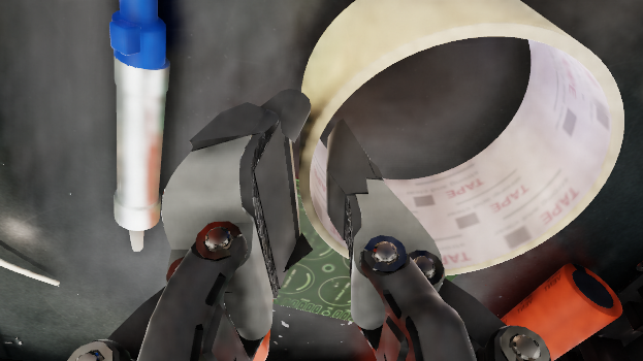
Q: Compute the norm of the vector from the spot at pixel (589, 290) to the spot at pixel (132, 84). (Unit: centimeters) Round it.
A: They're about 25 centimeters apart.
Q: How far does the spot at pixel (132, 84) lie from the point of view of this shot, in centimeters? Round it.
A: Looks like 14 centimeters.
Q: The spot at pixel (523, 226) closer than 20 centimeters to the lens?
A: yes
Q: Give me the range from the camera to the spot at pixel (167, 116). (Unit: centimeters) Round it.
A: It's roughly 17 centimeters from the lens.
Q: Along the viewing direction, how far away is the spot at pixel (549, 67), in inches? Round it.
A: The spot at pixel (549, 67) sits about 5 inches away.
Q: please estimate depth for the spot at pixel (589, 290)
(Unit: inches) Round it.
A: I'd say 9 inches.
